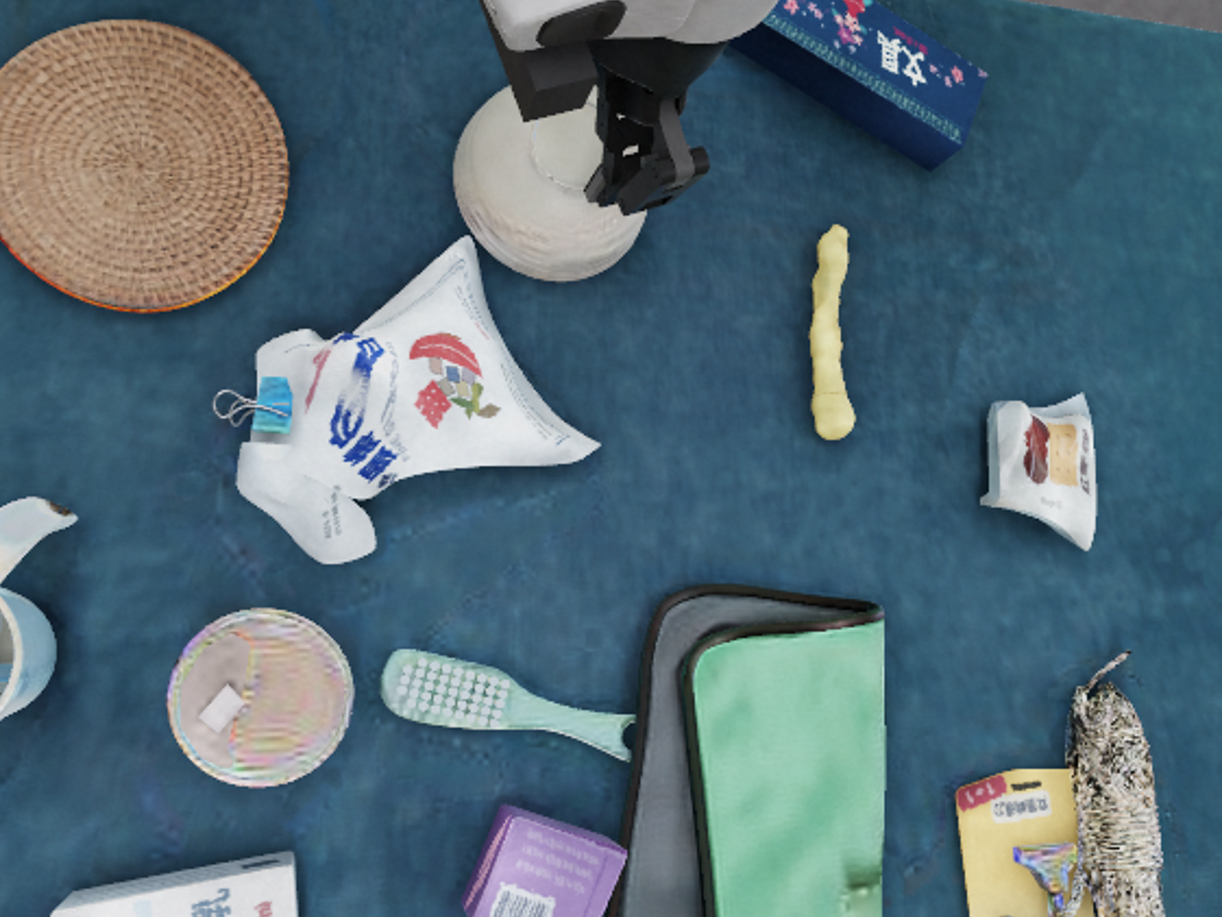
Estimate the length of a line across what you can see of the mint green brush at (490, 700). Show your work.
Real size: about 14.1 cm
Endpoints: (381, 678), (624, 727)
Size in the image = sqrt((624 - 381)^2 + (727 - 678)^2) = 248 px
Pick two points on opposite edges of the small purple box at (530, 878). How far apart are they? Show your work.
Real size: about 7.5 cm
Endpoints: (479, 856), (605, 910)
Size in the image = sqrt((605 - 479)^2 + (910 - 856)^2) = 137 px
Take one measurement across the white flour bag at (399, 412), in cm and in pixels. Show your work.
Real size: about 16.0 cm
Endpoints: (244, 496), (509, 354)
Size in the image = sqrt((509 - 244)^2 + (496 - 354)^2) = 301 px
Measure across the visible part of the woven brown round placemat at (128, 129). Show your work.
Real size: about 15.7 cm
Endpoints: (128, 20), (128, 311)
Size in the image = 311 - 20 = 291 px
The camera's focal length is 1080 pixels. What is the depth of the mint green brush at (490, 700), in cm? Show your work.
Distance = focal length * real size / size in the image = 1080 * 14.1 / 248 = 61.4 cm
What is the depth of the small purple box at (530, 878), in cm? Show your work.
Distance = focal length * real size / size in the image = 1080 * 7.5 / 137 = 59.1 cm
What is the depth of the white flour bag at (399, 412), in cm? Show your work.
Distance = focal length * real size / size in the image = 1080 * 16.0 / 301 = 57.4 cm
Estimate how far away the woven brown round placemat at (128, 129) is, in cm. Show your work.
Distance = focal length * real size / size in the image = 1080 * 15.7 / 291 = 58.3 cm
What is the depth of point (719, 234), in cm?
66.6
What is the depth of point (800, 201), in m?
0.682
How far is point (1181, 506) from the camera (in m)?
0.751
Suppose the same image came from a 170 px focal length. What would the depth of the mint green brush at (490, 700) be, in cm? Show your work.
Distance = focal length * real size / size in the image = 170 * 14.1 / 248 = 9.7 cm
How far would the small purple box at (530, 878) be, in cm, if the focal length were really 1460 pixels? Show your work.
Distance = focal length * real size / size in the image = 1460 * 7.5 / 137 = 79.9 cm
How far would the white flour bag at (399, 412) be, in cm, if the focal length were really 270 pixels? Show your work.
Distance = focal length * real size / size in the image = 270 * 16.0 / 301 = 14.4 cm
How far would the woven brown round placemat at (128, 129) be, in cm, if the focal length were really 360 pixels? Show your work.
Distance = focal length * real size / size in the image = 360 * 15.7 / 291 = 19.4 cm
